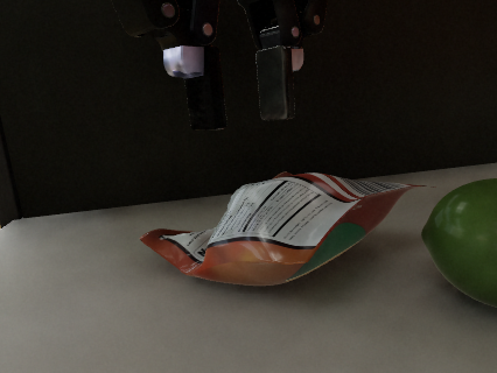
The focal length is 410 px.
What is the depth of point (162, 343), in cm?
17.5
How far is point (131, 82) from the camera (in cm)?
38.3
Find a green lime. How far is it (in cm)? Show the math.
Position in the image: (490, 241)
Edges: (492, 178), (492, 306)
Span in the image = 306 − 178 = 128 px
Actual span ≈ 5.3 cm
Depth = focal length × actual span / span in the image = 410 × 5.3 / 128 = 17.0 cm
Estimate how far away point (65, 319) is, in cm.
20.1
